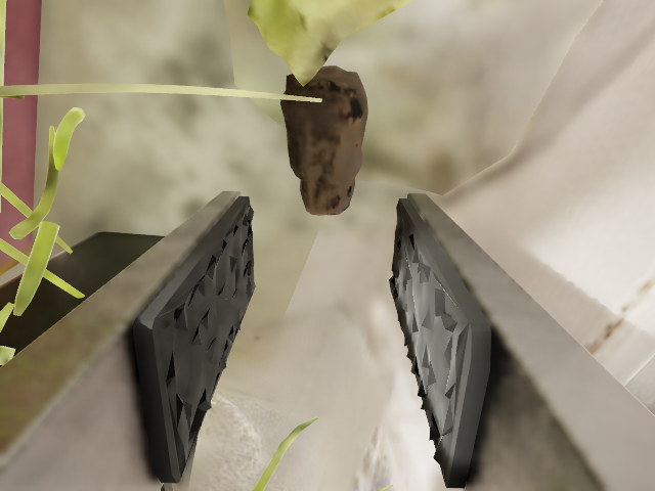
Question: left or right of the jaws: the point at (x=274, y=165)
Answer: Left!

Question: Give me the in-plane correction for aiming the gripper at the point at (x=49, y=269). Use mm.
Answer: That's 77mm left and 15mm down.

Question: Is my end effector aligned on the point at (x=137, y=116) inside 30mm? (yes/no)
Answer: No

Question: In the direction the gripper is pointing, how far off is the point at (x=137, y=116)? Use mm.
Answer: 48mm in the pointing direction.

Question: How far should the fingers shift up or down, in the wrist frame, to be in line with the point at (x=274, y=165)? Use mm.
Answer: Estimate: 9mm up.

